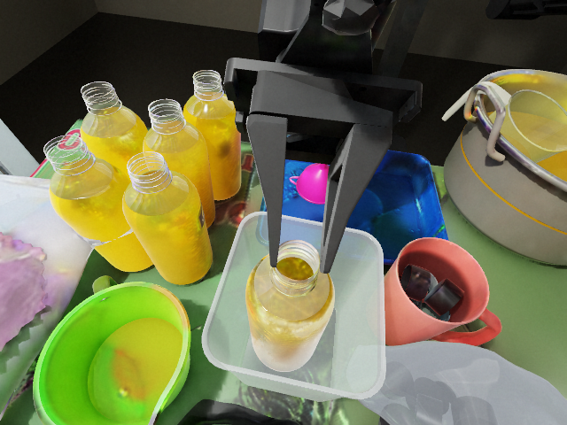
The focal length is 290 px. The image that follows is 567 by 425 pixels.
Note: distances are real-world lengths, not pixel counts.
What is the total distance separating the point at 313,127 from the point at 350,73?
3.2cm

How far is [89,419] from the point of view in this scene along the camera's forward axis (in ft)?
0.71

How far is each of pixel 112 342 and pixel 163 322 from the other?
0.05m

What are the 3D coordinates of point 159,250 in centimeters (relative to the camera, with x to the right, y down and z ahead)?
(-11.0, 3.3, 25.7)

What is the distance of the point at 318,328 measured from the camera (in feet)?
0.60

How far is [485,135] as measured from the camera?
35.3 centimetres

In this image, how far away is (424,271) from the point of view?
0.26m

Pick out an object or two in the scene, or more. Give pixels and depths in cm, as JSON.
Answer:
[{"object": "green plastic dipper", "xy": [87, 382], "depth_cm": 25.0}, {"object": "filled orange juice bottle", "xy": [302, 305], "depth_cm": 17.2}, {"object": "black cap", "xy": [419, 288], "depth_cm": 24.9}]

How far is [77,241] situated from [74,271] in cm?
2.7

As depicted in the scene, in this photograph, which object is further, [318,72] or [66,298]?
[66,298]

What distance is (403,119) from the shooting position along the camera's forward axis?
16.0 centimetres

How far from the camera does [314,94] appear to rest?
0.476 feet

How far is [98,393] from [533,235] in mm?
481

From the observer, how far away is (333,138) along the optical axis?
7.47 inches

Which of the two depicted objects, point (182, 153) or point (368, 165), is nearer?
point (368, 165)

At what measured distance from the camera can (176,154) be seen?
26.4 centimetres

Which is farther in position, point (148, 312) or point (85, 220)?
point (148, 312)

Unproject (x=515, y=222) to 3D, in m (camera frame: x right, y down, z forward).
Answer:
(0.279, 0.012, 0.350)
